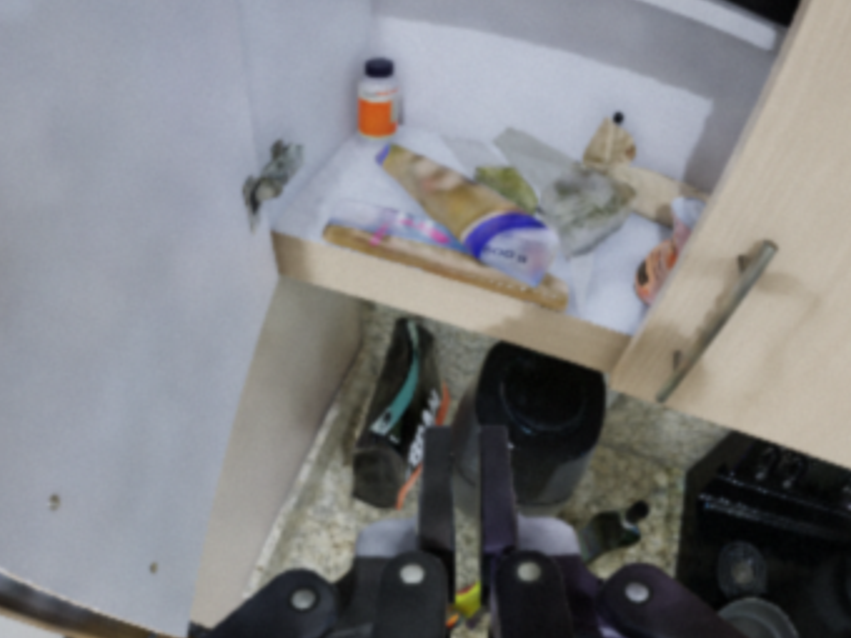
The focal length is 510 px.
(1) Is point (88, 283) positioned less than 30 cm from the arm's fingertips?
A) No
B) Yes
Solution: B
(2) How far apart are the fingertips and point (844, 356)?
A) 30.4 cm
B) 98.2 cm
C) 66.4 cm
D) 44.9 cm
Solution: D
